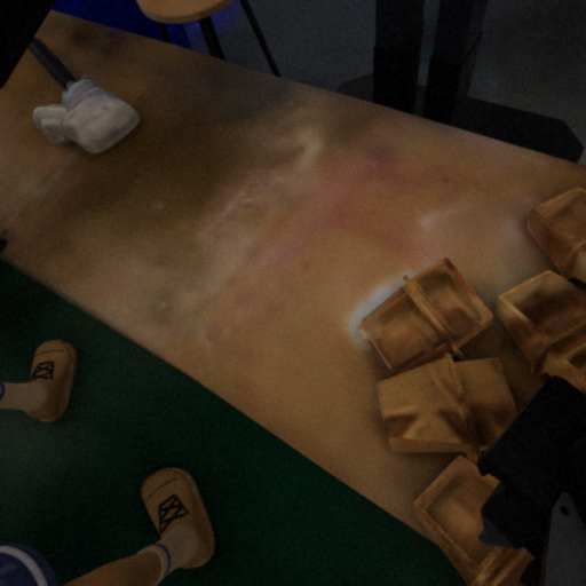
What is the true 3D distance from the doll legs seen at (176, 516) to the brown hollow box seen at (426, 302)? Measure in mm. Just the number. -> 234
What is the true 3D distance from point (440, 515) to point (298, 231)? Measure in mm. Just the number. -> 253
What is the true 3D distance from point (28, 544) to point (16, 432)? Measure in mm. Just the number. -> 91
